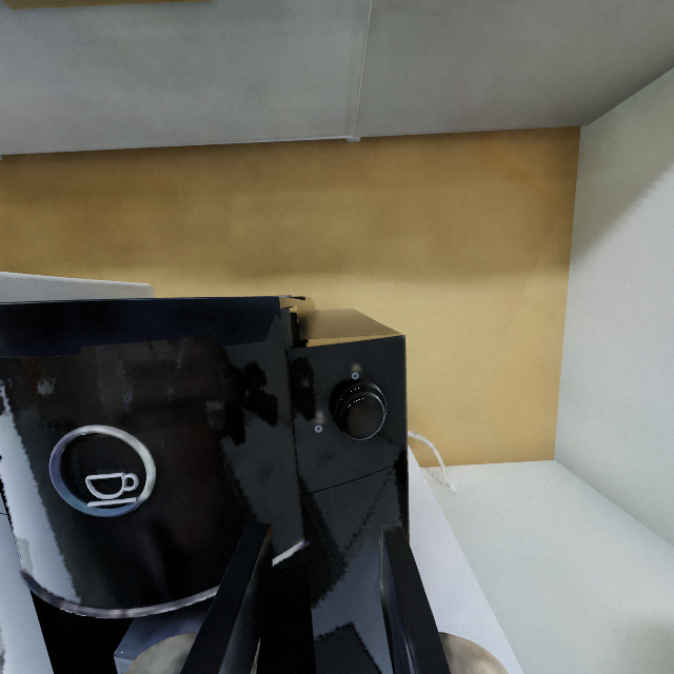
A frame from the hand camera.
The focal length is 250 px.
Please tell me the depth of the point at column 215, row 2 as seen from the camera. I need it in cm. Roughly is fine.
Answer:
The estimated depth of the point at column 215, row 2 from the camera is 29 cm.
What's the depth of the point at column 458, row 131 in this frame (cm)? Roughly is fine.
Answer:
Relative to the camera, the point at column 458, row 131 sits at a depth of 55 cm.
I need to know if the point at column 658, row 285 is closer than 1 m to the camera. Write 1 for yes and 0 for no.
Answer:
1
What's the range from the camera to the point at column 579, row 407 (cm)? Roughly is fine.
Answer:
Seen from the camera, the point at column 579, row 407 lies at a depth of 61 cm.
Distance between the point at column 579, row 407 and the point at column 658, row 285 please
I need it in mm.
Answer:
The point at column 579, row 407 and the point at column 658, row 285 are 306 mm apart.
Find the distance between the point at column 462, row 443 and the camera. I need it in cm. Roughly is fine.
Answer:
Seen from the camera, the point at column 462, row 443 lies at a depth of 68 cm.
